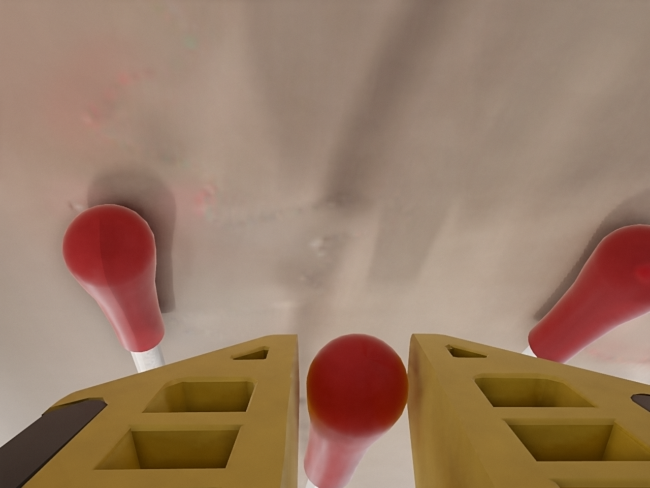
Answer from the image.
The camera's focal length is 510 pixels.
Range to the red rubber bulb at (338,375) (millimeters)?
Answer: 72 millimeters
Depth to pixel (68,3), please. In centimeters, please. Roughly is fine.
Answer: 7 centimeters
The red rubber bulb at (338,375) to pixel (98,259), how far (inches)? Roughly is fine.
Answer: 2 inches
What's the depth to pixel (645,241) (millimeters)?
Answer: 89 millimeters
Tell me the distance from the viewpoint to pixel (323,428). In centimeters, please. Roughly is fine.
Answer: 8 centimeters
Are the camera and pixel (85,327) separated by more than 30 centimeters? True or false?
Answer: false
